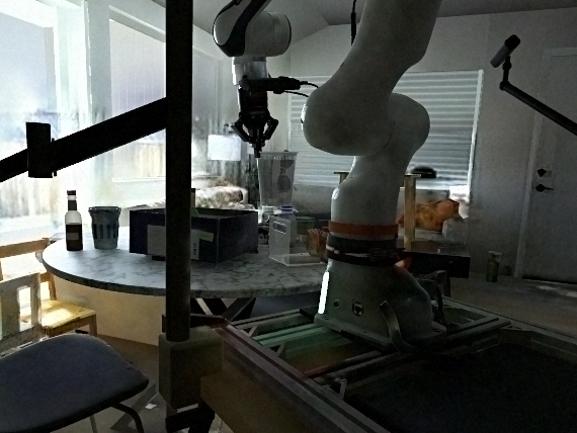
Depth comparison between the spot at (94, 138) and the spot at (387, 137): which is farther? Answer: The spot at (387, 137)
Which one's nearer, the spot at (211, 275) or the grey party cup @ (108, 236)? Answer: The spot at (211, 275)
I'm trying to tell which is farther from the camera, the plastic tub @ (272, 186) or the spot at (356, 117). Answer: The plastic tub @ (272, 186)
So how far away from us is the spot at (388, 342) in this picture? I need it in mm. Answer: 637 mm
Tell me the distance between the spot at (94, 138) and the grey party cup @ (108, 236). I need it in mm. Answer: 796 mm
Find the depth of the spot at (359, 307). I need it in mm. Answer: 696 mm
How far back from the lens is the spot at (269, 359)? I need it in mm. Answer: 598 mm
